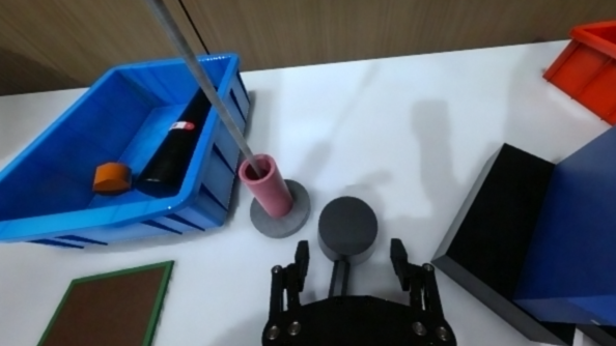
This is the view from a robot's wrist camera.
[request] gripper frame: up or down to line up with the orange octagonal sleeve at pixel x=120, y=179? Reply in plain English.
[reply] For pointing at the orange octagonal sleeve at pixel x=120, y=179, the required vertical shift in the end effector's frame is up.
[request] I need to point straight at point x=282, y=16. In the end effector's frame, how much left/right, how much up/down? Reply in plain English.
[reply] The alignment correction needed for point x=282, y=16 in the gripper's frame is 10.4cm to the left and 25.7cm up.
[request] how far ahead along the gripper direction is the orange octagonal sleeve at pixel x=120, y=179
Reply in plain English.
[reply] Roughly 6.2cm.
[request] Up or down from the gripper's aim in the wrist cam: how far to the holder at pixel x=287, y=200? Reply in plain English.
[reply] You need 2.7cm up.
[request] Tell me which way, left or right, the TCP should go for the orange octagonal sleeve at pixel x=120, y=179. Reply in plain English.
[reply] Left, as far as I can tell.
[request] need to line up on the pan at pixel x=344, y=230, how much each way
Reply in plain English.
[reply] 0.4cm to the left and 1.0cm up to line up with the pan at pixel x=344, y=230.
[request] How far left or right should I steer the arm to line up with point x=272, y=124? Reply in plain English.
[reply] Probably 10.9cm to the left.
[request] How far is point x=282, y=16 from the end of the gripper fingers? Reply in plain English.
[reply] 37.0cm from the fingertips.
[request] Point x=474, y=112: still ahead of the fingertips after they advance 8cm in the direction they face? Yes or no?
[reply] yes
